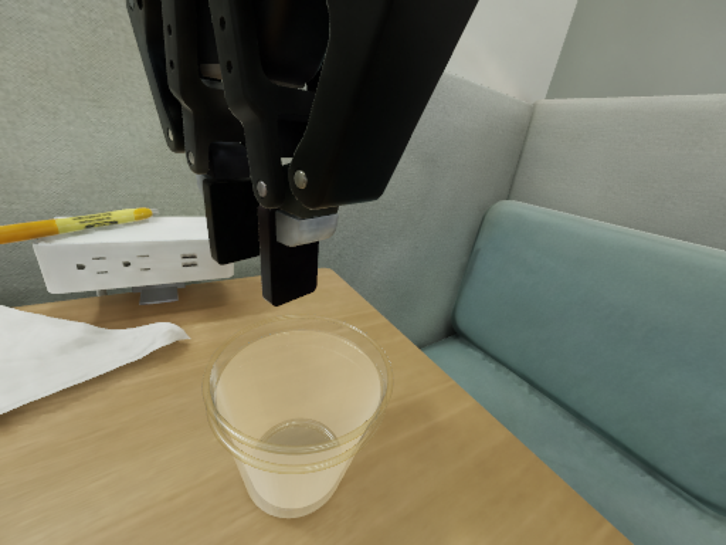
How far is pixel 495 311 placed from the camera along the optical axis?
2.375ft

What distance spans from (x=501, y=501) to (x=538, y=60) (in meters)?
0.970

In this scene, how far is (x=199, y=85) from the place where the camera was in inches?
3.89

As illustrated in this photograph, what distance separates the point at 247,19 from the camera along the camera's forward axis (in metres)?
0.071

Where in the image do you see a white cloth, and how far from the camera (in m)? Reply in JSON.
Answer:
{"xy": [75, 347], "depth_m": 0.239}

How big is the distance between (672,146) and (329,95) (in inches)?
30.47

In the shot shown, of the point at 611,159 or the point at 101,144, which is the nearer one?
the point at 101,144

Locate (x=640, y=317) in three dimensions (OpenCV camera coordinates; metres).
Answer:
(0.474, 0.076, 0.508)

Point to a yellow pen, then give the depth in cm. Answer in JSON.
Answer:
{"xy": [10, 233], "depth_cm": 20.9}

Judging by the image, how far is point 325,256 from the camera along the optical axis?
554mm

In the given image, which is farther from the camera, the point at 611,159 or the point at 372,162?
the point at 611,159

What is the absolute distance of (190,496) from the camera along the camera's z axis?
6.49 inches

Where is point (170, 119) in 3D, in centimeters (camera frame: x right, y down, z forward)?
(-7.6, -6.1, 11.8)

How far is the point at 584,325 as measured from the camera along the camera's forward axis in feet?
1.882

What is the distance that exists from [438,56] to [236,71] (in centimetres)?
4.9

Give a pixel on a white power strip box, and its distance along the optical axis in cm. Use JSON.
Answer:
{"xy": [145, 254], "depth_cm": 25.7}

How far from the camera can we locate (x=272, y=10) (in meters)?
0.070

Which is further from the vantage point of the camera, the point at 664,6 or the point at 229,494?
the point at 664,6

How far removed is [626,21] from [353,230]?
1.150 metres

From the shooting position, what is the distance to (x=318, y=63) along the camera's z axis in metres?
0.087
